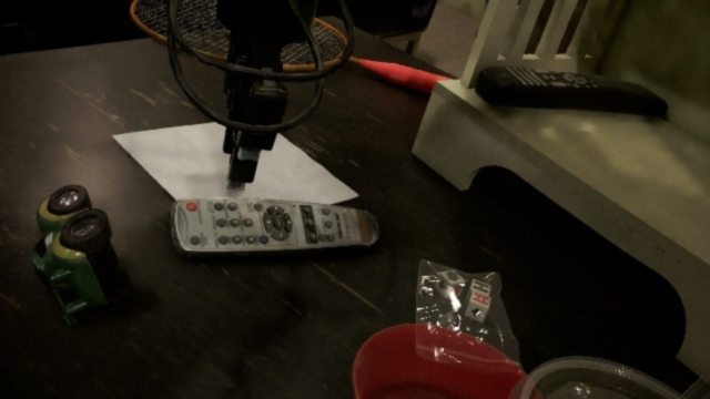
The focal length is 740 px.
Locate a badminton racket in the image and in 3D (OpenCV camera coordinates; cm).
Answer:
[393, 73], at (5.0, -16.3, 95.6)

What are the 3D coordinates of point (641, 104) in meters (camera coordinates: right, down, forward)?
(0.311, -0.103, 0.801)

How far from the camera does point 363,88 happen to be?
93.3 cm

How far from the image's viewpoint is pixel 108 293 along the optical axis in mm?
468

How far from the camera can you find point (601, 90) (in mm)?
773

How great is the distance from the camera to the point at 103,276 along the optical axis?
46.2 cm

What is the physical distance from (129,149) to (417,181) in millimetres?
282

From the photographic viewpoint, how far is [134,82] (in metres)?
0.78

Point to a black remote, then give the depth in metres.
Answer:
[509, 93], 0.727 metres

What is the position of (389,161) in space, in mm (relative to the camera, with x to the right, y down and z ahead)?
(37, -40, 774)

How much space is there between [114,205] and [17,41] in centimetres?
69.8

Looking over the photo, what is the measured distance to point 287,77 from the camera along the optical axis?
0.41m

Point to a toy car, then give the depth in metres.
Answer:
[83, 273], 0.447 metres

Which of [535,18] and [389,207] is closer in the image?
[389,207]

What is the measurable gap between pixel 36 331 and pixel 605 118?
1.975ft

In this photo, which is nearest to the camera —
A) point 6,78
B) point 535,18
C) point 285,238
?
point 285,238

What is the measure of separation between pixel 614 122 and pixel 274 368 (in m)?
0.49

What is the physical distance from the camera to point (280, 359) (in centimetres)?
48.3

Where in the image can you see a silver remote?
(206, 226)

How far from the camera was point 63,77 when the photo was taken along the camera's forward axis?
0.75 meters

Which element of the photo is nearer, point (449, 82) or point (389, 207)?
point (389, 207)
